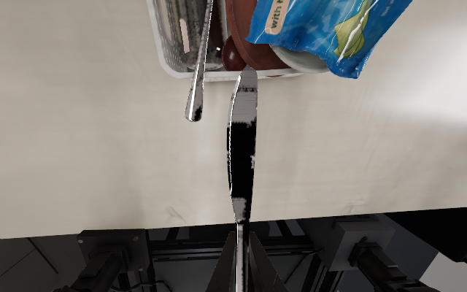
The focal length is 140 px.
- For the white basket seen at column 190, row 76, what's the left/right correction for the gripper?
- Left: 5.2 cm.
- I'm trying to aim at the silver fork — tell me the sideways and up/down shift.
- Left: 5.0 cm; up: 11.1 cm.
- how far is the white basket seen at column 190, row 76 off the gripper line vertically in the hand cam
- Up: 13.2 cm.
